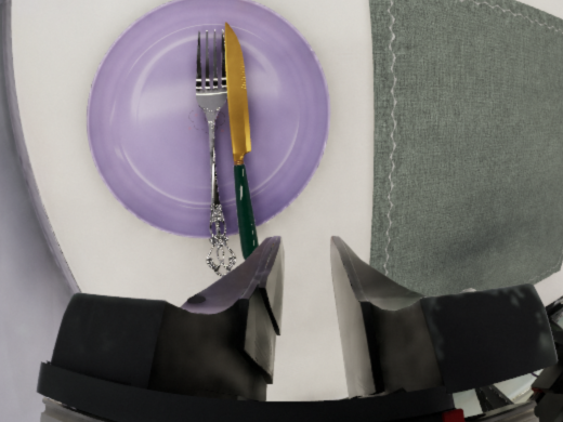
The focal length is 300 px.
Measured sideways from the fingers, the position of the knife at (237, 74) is 5 centimetres left.
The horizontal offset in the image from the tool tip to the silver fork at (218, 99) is 7 centimetres left.
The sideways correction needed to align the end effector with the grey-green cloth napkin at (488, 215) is 25 centimetres right.
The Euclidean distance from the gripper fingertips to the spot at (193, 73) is 17 centimetres.
